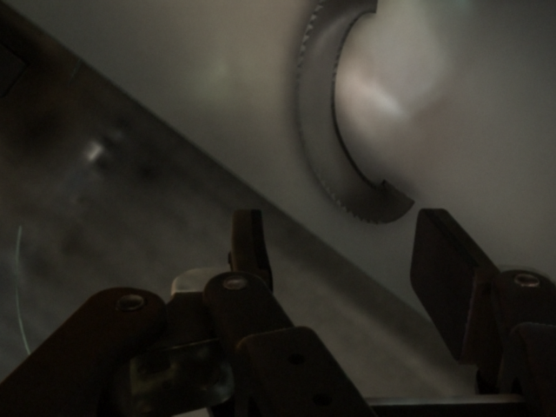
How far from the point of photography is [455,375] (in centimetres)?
114.7

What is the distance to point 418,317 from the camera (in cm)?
111.4

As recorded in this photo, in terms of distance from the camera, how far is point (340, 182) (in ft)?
0.845

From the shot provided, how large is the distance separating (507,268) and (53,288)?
98.6 cm

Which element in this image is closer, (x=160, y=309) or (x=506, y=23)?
(x=160, y=309)

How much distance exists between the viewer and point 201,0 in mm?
248

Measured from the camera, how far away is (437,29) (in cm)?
26.0

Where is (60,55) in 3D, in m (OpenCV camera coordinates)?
(-0.315, -0.222, 0.953)

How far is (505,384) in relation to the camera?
107mm

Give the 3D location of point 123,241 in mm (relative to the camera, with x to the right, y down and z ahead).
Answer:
(-241, 51, 1028)

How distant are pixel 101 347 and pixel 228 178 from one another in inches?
36.47

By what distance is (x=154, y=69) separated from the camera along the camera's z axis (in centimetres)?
25.1

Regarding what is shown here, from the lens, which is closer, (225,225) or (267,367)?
(267,367)

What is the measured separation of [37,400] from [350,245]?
7.81 inches

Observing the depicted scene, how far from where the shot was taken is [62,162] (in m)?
0.989

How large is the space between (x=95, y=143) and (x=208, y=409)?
912 millimetres
